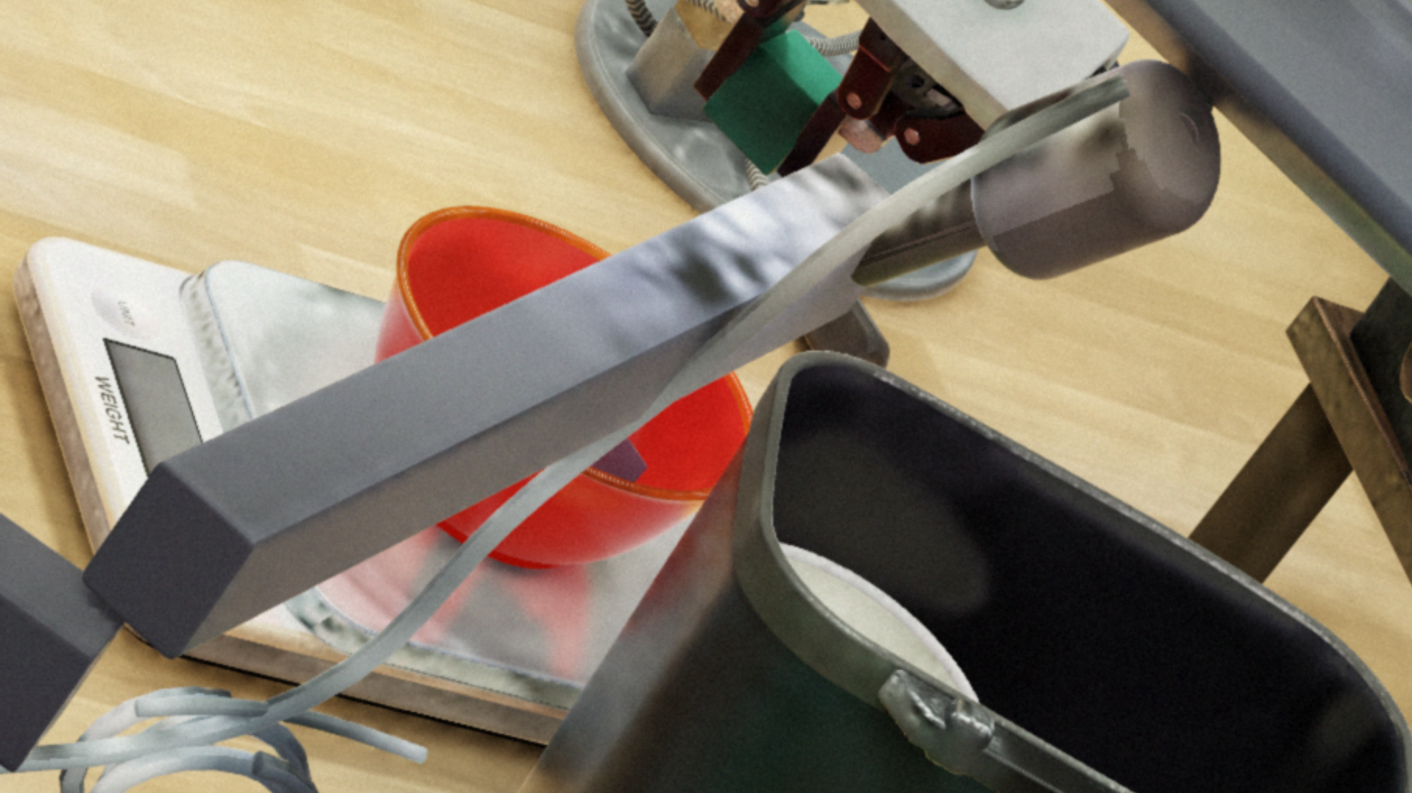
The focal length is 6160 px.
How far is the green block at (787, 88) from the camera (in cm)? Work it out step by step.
Real size ≈ 3.5 cm
Endpoints: (733, 143), (821, 55)
Apparent size = √((821 - 733)² + (143 - 55)²) = 124 px
Depth = focal length · real size / apparent size = 6160 · 3.5 / 124 = 173.9 cm
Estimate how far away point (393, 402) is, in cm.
98.3
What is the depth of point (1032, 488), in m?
1.538
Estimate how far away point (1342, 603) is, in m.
1.953
